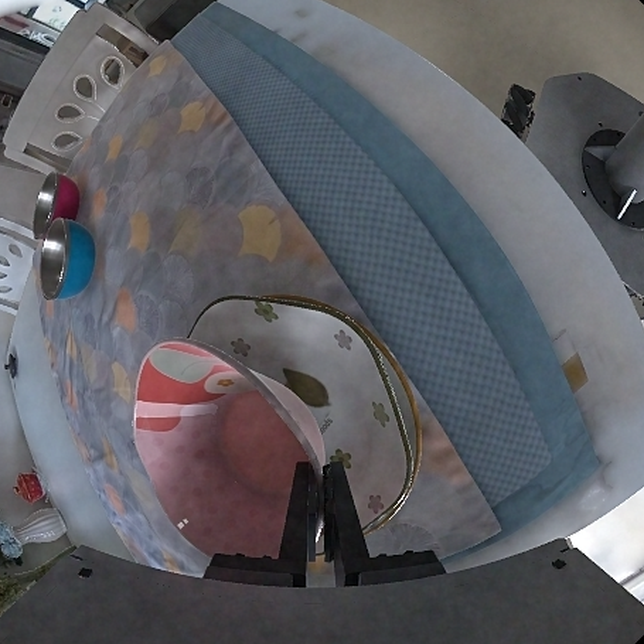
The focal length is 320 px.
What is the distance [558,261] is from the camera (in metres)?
0.178

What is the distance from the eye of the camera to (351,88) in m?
0.230

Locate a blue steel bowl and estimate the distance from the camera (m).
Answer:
(70, 252), 0.317 m

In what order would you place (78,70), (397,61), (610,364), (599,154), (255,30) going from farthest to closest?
(599,154)
(78,70)
(255,30)
(397,61)
(610,364)

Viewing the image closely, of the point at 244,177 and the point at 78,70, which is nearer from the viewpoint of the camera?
the point at 244,177

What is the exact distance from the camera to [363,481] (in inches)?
7.92

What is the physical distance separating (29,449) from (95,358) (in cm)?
76.6

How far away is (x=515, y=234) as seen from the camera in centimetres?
19.0

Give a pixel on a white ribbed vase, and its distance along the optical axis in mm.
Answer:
[36,527], 464 mm

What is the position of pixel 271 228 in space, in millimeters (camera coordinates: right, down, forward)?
(-43, -80, 258)

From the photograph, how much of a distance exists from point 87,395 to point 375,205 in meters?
0.506

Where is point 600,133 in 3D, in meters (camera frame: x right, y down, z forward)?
(0.653, -0.433, 0.432)

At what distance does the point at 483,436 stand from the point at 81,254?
1.627 ft

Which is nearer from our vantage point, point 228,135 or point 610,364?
point 610,364

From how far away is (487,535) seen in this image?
18.6 cm

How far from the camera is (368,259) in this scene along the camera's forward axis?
0.230m

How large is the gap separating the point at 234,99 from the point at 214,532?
40.6 cm

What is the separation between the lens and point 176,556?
331 millimetres

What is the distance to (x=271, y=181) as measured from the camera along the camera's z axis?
25.5 cm

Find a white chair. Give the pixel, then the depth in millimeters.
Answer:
(31, 108), 332 millimeters
